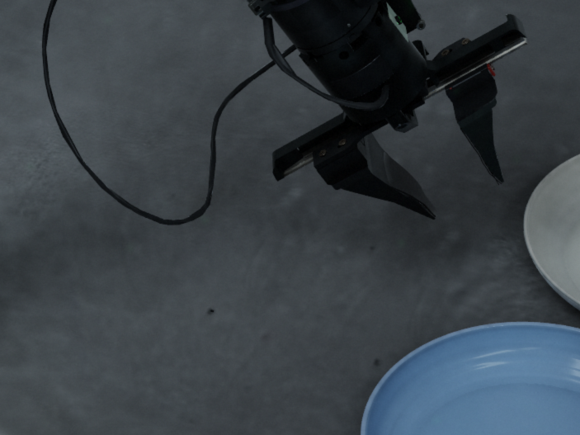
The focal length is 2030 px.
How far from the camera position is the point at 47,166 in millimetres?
1409

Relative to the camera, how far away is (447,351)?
1225mm

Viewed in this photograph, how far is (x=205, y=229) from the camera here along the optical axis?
4.437 feet

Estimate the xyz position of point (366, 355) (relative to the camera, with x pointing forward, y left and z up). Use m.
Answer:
(1.254, -0.047, -0.085)

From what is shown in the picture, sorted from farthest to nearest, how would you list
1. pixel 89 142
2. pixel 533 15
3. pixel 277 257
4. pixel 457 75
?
pixel 533 15 > pixel 89 142 > pixel 277 257 > pixel 457 75

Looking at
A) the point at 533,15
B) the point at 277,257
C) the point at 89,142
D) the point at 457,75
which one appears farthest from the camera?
the point at 533,15

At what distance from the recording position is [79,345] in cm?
126.4

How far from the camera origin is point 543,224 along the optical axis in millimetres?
1332

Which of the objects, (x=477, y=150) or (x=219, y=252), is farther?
(x=219, y=252)

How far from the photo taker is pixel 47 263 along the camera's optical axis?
4.352 ft

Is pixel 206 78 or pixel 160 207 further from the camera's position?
pixel 206 78

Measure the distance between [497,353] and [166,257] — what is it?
235 mm

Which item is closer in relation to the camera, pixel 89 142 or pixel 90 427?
pixel 90 427

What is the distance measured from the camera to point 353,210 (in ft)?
4.49

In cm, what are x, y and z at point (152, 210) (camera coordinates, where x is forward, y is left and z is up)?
(136.9, 9.3, 0.4)

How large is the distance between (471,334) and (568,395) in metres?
0.07

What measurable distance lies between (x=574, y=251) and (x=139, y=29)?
15.96 inches

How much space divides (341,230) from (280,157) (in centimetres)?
13.0

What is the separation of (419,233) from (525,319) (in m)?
0.11

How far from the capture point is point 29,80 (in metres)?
1.49

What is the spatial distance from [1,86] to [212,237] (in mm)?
238

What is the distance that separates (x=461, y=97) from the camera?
120.7 cm

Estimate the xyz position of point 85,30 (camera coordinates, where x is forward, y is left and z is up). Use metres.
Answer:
(1.542, 0.155, 0.141)
